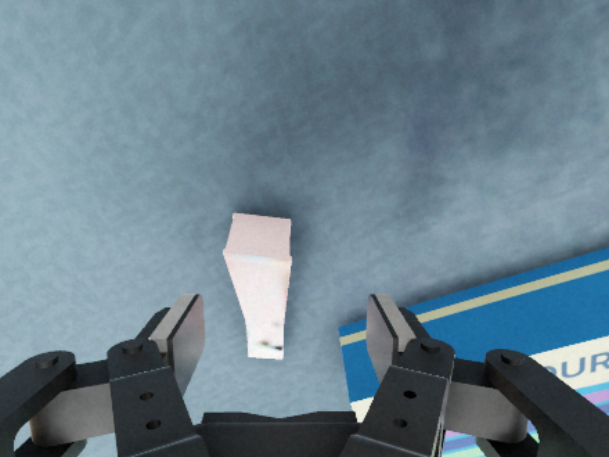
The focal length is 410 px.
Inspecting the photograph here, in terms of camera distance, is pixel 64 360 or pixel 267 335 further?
pixel 267 335

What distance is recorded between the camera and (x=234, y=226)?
17.6 cm

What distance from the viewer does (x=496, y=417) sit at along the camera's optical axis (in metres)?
0.099

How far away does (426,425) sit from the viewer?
0.229ft

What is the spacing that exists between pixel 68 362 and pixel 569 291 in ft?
0.653

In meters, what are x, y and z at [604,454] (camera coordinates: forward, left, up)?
(0.070, -0.052, -0.039)

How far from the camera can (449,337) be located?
189 millimetres

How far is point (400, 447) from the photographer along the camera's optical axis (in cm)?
6.4

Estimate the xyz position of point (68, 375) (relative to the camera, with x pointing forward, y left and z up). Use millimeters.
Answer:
(96, 56, -35)

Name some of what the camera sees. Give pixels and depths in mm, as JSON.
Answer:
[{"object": "pink block", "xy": [248, 241], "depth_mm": 166}]

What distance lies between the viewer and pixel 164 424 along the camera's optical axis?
2.73 inches

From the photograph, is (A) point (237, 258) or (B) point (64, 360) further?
(A) point (237, 258)

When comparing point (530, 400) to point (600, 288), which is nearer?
point (530, 400)

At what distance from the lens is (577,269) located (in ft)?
0.649

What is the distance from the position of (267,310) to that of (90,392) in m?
0.096

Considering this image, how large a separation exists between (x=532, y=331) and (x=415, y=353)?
10.2cm

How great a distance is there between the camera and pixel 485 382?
0.100 meters

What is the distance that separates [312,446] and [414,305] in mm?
152
